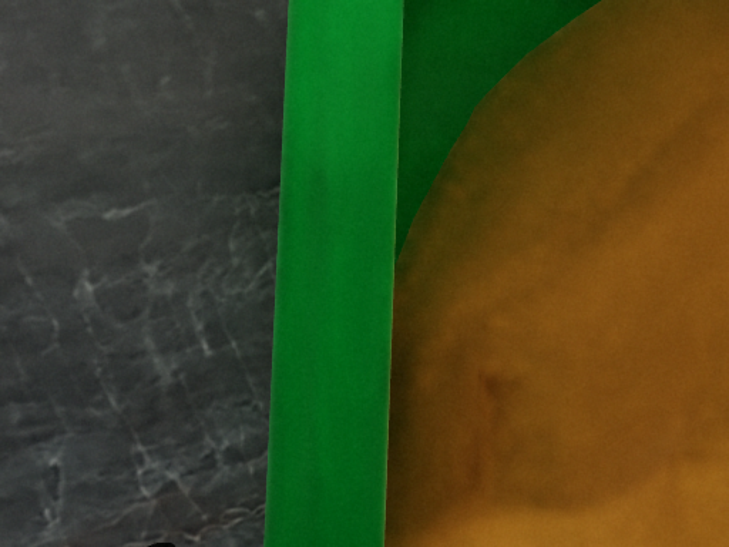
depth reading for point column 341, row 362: 7 centimetres
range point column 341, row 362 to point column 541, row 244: 5 centimetres
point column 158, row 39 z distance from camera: 17 centimetres
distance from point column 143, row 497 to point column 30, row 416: 4 centimetres
